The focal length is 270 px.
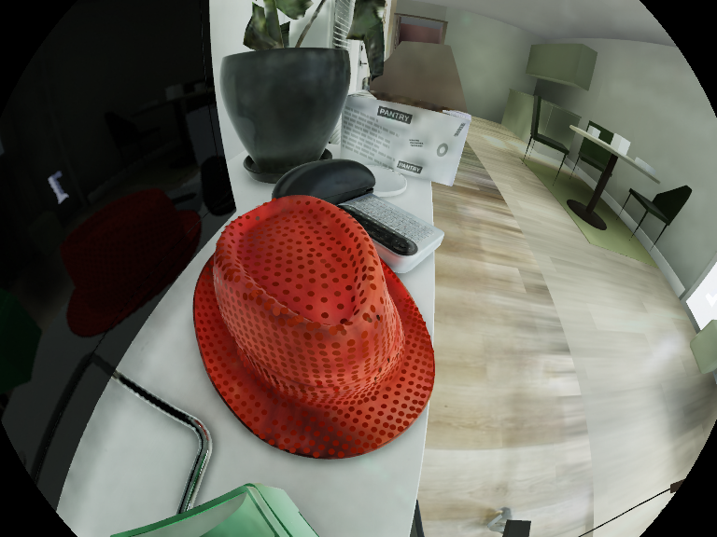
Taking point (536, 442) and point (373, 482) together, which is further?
point (536, 442)

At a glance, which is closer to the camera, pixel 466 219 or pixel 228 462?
pixel 228 462

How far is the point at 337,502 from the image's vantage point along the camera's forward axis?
5.42 inches

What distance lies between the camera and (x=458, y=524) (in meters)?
0.468

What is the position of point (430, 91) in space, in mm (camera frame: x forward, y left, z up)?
(491, -161, 393)

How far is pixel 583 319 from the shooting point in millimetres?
1028

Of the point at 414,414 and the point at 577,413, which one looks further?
the point at 577,413

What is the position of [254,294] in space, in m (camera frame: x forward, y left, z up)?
(0.151, 0.062, -0.015)

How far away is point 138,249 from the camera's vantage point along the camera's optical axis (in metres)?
0.173

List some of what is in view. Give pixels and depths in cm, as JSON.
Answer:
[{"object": "potted plant", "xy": [300, 97], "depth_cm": 32.2}, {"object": "red hat", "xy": [351, 355], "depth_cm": 14.9}]

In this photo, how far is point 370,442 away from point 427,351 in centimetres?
9.8

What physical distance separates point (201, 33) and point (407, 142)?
398 mm

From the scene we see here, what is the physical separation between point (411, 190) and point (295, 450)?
0.434 m

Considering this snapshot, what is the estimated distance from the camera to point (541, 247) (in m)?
1.439

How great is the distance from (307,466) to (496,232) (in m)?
1.650

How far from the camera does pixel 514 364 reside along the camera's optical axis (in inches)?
34.00

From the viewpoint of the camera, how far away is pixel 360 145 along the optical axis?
50.3cm

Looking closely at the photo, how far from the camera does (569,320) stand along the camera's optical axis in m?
1.023
